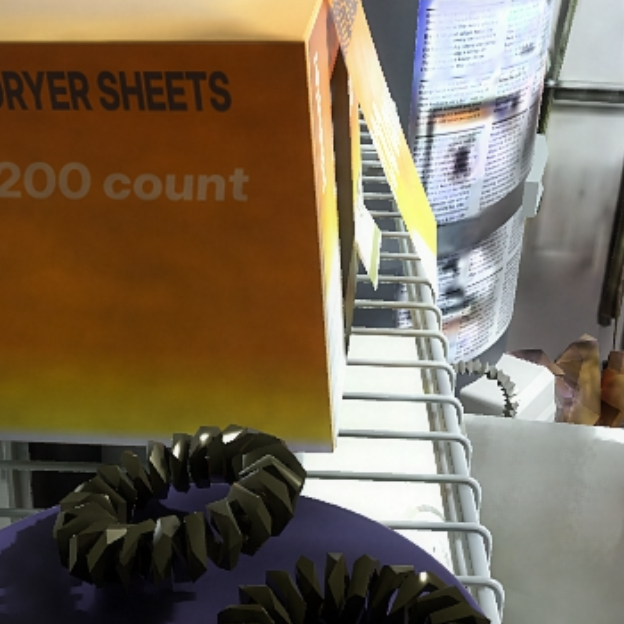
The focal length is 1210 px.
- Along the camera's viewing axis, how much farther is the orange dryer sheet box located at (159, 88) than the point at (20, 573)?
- 13.0cm
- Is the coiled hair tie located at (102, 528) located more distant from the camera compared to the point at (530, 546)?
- nope
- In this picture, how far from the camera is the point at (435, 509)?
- 75.2cm
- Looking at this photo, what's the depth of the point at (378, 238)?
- 49.3cm
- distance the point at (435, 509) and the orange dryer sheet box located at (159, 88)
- 49.1cm
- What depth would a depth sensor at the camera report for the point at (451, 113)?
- 108.4cm
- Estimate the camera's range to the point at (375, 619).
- 16.7cm
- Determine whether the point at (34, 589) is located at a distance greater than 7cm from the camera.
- yep
